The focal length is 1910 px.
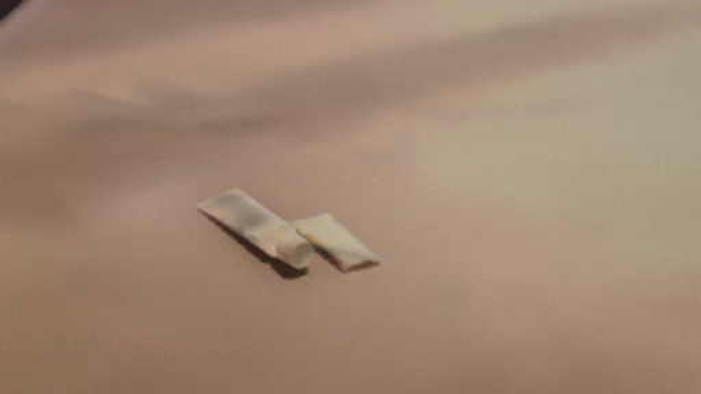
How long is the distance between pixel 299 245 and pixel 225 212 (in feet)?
0.132

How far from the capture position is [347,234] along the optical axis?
0.687m

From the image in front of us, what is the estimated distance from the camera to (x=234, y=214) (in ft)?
2.254

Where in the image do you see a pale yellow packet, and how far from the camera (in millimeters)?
(344,246), 681 millimeters

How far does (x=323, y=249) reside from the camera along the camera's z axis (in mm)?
680

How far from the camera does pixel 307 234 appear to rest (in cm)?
68.6

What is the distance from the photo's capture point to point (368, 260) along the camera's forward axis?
2.217 feet

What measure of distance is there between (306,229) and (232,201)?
0.030m

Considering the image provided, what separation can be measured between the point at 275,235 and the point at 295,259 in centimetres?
1.2

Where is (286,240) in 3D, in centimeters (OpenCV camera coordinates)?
(-2.2, 1.5, 66.6)

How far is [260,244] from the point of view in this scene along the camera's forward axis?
67.3 centimetres

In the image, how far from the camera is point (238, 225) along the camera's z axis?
682mm

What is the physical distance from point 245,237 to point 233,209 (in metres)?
0.015

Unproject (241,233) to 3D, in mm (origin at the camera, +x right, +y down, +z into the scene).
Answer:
(-39, 13, 681)

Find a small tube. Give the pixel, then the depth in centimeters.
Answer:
[237, 208], 69.0 centimeters

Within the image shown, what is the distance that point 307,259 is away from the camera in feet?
2.189
